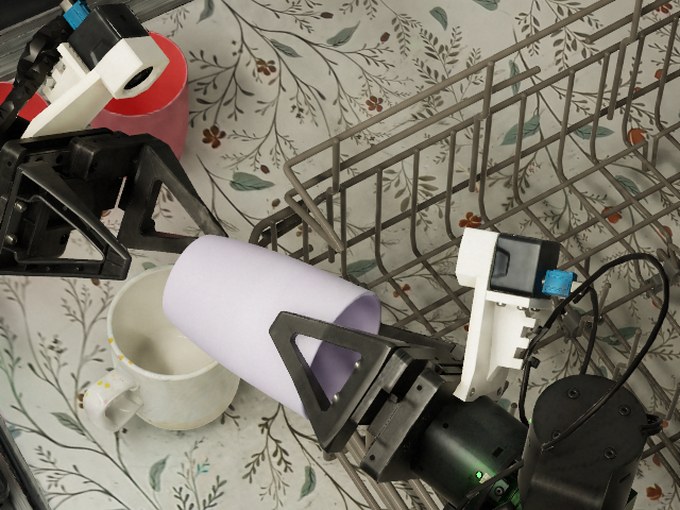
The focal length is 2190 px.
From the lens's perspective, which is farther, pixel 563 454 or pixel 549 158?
pixel 549 158

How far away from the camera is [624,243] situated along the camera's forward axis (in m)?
1.564

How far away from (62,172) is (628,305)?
0.498 meters

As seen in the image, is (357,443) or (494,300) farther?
(357,443)

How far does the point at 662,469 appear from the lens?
1535 mm

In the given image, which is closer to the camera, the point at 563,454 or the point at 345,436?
the point at 563,454

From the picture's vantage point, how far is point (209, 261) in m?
1.204

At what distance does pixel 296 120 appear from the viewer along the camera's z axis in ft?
5.527

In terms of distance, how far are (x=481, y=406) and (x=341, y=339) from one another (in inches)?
3.23

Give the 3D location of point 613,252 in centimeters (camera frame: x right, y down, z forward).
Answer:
(20.3, -0.2, 162.6)

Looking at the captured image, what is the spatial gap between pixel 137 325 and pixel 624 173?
1.289 feet

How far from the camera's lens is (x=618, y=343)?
5.204 ft

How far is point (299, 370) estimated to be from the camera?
115.7 centimetres

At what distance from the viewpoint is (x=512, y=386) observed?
156.8 centimetres

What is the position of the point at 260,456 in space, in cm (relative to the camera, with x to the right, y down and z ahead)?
(-5.6, 14.1, 153.8)

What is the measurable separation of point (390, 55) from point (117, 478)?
41.3 centimetres

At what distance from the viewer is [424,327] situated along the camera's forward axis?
62.68 inches
